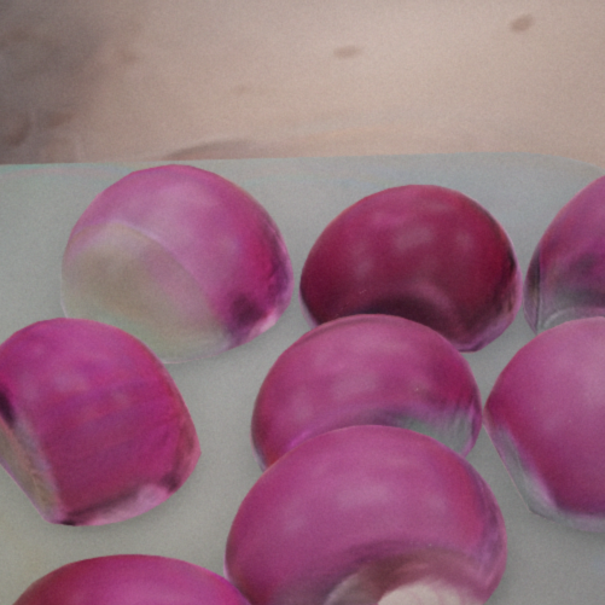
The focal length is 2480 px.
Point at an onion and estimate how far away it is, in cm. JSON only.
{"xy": [358, 548], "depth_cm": 44.1}
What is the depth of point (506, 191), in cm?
53.6
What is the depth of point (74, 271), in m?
0.510
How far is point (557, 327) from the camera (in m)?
0.478
